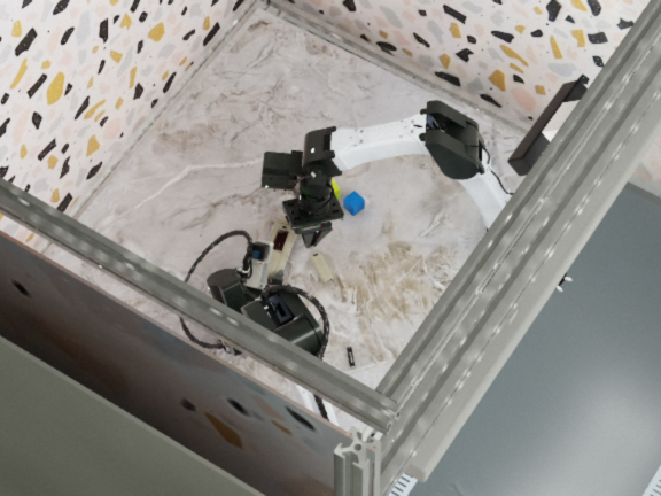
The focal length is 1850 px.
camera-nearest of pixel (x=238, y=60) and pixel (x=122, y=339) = Pixel (x=122, y=339)
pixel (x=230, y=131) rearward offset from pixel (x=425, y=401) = 1.41 meters
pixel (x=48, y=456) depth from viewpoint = 2.39 meters
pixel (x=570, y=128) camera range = 2.27 meters
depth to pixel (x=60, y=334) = 2.38 meters
